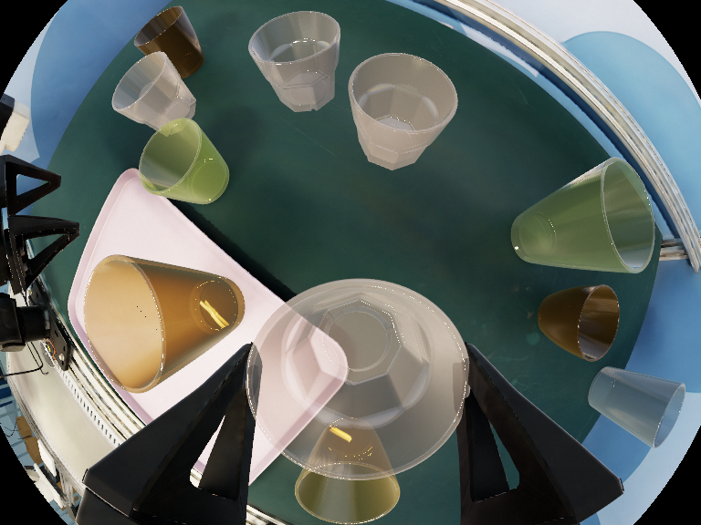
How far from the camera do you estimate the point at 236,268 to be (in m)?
0.25

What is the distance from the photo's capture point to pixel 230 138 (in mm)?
261

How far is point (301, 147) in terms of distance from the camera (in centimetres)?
25.8

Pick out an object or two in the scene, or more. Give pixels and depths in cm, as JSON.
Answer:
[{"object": "tall green glass", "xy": [618, 201], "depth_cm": 14.0}, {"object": "tall amber glass", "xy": [141, 315], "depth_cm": 16.7}, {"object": "small green glass", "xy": [183, 162], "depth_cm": 23.6}, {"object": "tall pale blue glass", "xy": [612, 401], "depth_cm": 18.3}, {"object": "clear glass", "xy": [384, 375], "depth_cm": 16.4}]

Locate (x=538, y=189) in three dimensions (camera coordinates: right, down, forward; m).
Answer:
(0.222, -0.087, 0.251)

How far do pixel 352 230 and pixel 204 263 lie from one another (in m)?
0.16

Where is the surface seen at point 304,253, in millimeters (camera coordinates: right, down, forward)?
(-44, -8, 253)

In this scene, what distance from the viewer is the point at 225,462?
0.07 m

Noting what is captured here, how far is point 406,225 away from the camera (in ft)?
0.83

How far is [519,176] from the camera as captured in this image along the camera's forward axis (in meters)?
0.25

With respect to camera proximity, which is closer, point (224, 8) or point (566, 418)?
point (566, 418)

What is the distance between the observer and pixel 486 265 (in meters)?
0.25

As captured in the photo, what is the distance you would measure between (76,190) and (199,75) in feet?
0.95

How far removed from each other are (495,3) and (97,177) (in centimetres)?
59.6

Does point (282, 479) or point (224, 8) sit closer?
point (282, 479)

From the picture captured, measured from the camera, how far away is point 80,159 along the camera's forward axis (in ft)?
0.88

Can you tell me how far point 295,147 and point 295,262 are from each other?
121mm
